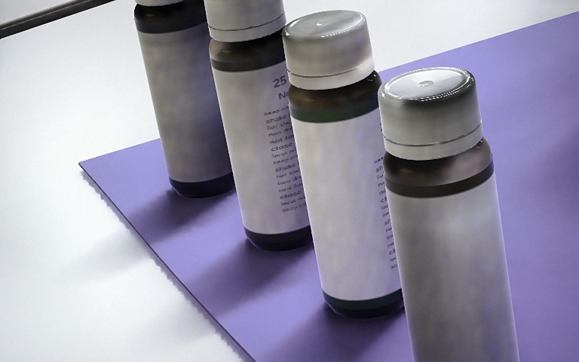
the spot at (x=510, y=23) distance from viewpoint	62.8 cm
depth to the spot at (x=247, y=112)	45.1 cm
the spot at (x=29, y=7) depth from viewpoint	76.6 cm
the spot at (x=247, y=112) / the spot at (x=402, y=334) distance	8.0 cm
